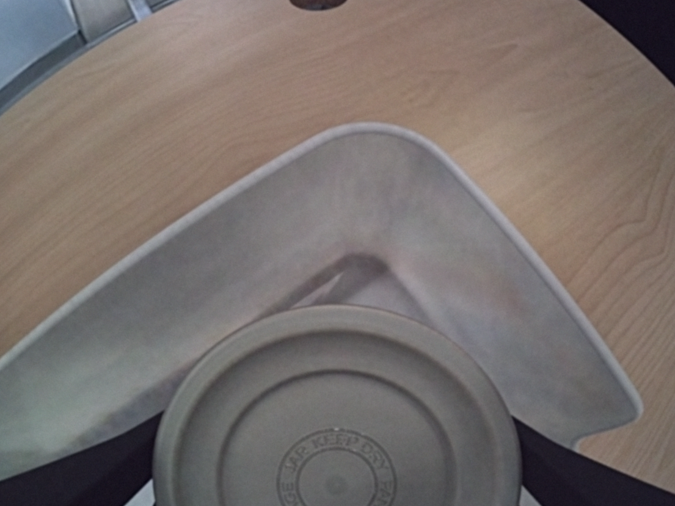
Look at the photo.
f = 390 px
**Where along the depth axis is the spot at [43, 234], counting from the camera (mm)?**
196

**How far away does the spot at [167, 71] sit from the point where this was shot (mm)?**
240

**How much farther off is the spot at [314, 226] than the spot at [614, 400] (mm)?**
57

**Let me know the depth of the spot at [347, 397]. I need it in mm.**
79

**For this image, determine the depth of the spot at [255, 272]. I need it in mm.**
140

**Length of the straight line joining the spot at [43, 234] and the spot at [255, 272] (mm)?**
167

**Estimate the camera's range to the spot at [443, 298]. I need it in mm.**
148

